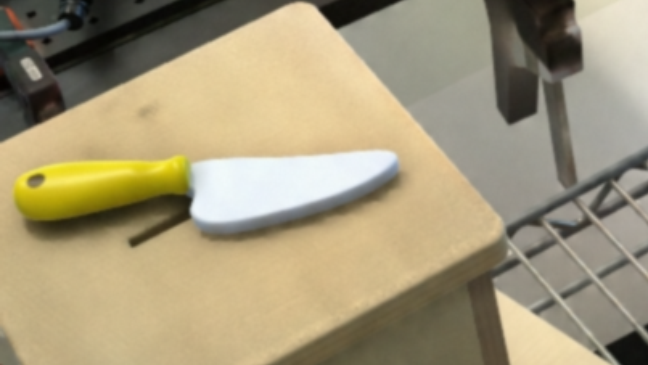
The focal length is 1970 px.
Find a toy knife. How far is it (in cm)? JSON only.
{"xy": [283, 192], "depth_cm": 63.7}
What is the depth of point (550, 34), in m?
1.05
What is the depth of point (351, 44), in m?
2.14
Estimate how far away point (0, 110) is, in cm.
97.8
